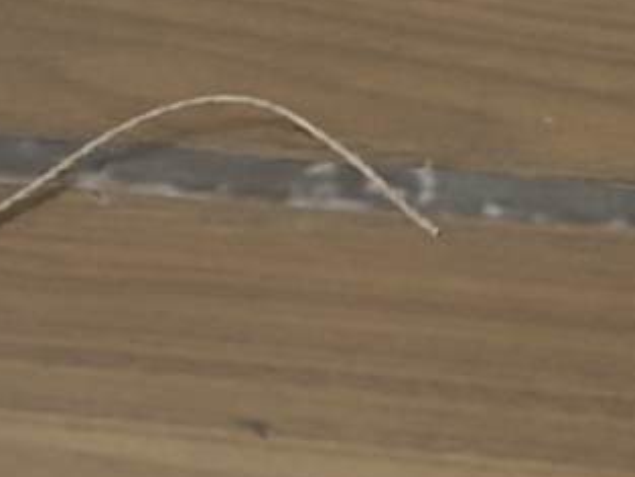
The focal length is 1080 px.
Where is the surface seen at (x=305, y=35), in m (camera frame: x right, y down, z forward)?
(-0.003, -0.058, 0.318)

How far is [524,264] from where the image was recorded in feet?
0.834

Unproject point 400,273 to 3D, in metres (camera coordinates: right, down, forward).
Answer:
(0.020, 0.008, 0.259)

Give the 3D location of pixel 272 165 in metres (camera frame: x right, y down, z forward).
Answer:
(-0.011, -0.019, 0.288)

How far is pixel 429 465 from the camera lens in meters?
0.226

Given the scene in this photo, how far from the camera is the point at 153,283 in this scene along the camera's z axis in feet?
0.888

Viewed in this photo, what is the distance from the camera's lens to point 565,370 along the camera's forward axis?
234mm

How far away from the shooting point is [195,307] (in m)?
0.264

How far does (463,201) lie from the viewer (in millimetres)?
270

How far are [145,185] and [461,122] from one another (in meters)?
0.084

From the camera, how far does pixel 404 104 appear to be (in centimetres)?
29.4

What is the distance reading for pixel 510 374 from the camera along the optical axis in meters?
0.236

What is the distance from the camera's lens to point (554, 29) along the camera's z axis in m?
0.303
